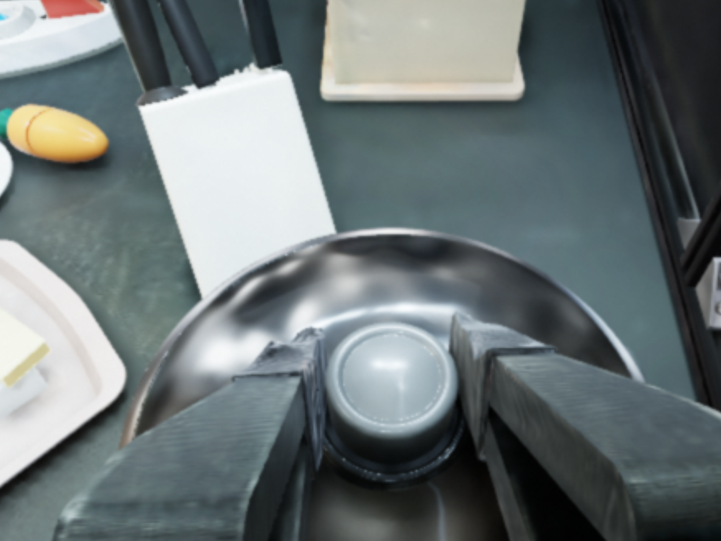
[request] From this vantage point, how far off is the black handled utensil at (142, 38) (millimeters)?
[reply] It's 314 millimeters away.
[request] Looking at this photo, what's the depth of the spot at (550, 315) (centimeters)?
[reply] Roughly 16.6 centimeters from the viewpoint.
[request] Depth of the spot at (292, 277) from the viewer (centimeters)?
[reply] The camera is 17.3 centimeters from the spot at (292, 277).
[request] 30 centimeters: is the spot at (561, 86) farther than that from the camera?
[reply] Yes.
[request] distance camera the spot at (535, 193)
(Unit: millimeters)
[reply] About 464 millimeters from the camera.
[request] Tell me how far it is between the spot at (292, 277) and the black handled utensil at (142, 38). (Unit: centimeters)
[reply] Best guess: 19.3 centimeters.
